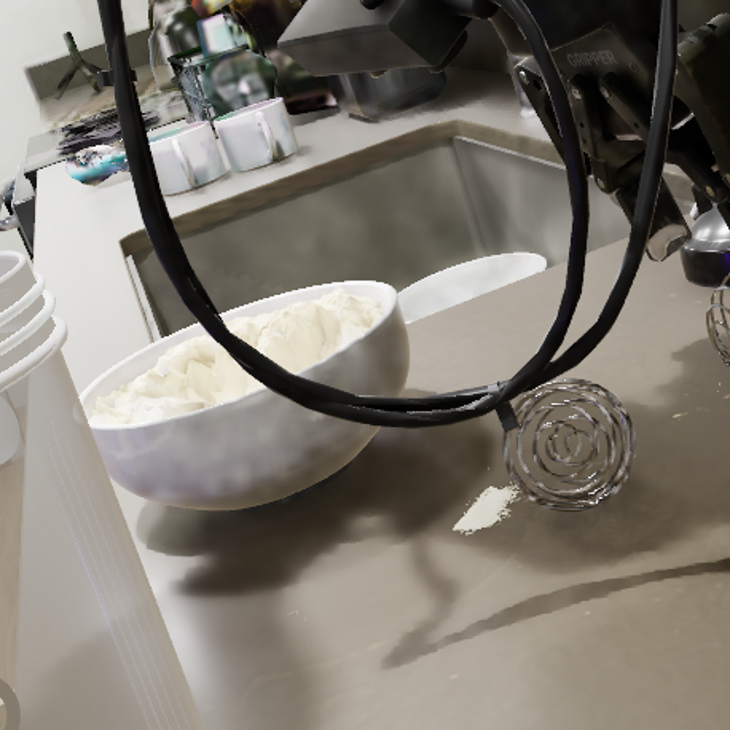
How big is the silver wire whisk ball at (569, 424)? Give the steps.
Real span ≈ 5.4 cm
Opposite edges: (569, 378), (569, 511)
Apparent span = 511 − 378 = 133 px
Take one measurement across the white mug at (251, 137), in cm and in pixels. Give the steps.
Real span ≈ 8.6 cm
Opposite edges: (223, 147), (291, 125)
Apparent span = √((291 − 223)² + (147 − 125)²) = 71 px
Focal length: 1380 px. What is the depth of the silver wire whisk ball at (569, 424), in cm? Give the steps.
Depth = focal length × real span / apparent span = 1380 × 5.4 / 133 = 56.0 cm
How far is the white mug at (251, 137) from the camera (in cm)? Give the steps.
Depth = focal length × real span / apparent span = 1380 × 8.6 / 71 = 167.2 cm
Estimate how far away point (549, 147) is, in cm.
127.1
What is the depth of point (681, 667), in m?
0.428
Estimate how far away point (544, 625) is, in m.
0.476
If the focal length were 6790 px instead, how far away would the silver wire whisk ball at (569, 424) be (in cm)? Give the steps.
Depth = focal length × real span / apparent span = 6790 × 5.4 / 133 = 275.7 cm
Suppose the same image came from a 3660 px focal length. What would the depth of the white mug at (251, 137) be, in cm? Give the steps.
Depth = focal length × real span / apparent span = 3660 × 8.6 / 71 = 443.3 cm
